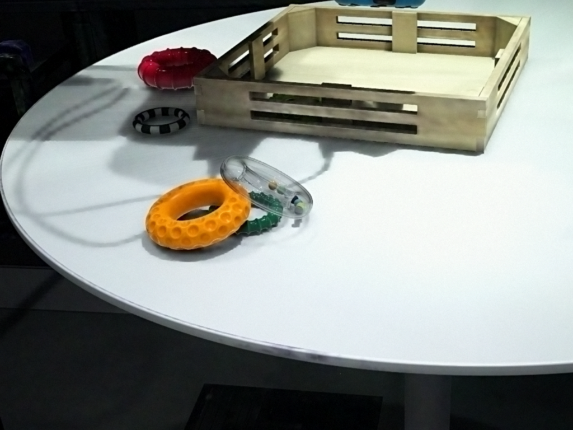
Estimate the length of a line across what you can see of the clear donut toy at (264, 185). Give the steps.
True span ≈ 8.2 cm
Edges: (221, 164), (311, 209)
Span in pixels = √((311 − 221)² + (209 − 164)²) = 101 px
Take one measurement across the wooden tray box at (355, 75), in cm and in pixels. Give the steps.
True span ≈ 32.5 cm
Edges: (203, 68), (515, 84)
Span in pixels = √((515 − 203)² + (84 − 68)²) = 312 px
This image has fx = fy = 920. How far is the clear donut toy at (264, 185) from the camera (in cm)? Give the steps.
Distance = focal length × true span ÷ span in pixels = 920 × 8.2 ÷ 101 = 74.7 cm
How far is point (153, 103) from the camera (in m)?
1.034
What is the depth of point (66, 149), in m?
0.932
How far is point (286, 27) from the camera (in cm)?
114.5
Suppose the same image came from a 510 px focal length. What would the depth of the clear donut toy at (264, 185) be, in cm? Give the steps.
Distance = focal length × true span ÷ span in pixels = 510 × 8.2 ÷ 101 = 41.4 cm
